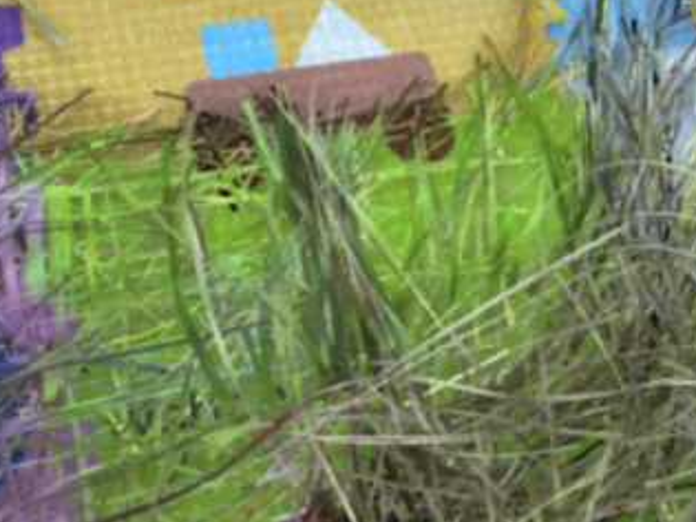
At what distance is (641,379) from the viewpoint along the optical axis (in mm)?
736

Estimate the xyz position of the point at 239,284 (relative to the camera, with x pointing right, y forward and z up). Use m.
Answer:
(-0.052, 0.744, -0.011)

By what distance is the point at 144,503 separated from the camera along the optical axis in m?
0.70

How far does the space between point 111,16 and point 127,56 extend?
0.093 feet

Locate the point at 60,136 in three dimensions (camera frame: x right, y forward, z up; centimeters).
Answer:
(-14.9, 80.6, 6.5)

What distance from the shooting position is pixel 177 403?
0.74 m

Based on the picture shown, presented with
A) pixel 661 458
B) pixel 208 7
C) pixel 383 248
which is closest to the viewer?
pixel 661 458

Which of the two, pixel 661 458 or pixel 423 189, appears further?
pixel 423 189

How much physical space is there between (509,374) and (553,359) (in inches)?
1.04

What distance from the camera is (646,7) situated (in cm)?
85.4

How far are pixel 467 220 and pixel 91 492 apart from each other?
0.23 meters

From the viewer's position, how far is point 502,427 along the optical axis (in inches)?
28.37

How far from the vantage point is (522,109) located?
32.08 inches

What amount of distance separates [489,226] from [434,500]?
14.7cm

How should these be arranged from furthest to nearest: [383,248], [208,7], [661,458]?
1. [208,7]
2. [383,248]
3. [661,458]

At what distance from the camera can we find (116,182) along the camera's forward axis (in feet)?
2.55

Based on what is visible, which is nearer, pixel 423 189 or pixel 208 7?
pixel 423 189

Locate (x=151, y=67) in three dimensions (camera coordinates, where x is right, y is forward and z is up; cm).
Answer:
(-10.6, 83.6, 10.4)

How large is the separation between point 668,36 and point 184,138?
279 mm

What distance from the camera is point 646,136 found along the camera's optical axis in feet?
2.62

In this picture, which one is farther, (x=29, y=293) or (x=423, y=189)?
(x=423, y=189)

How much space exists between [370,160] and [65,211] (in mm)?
162

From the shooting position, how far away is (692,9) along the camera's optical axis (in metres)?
0.88
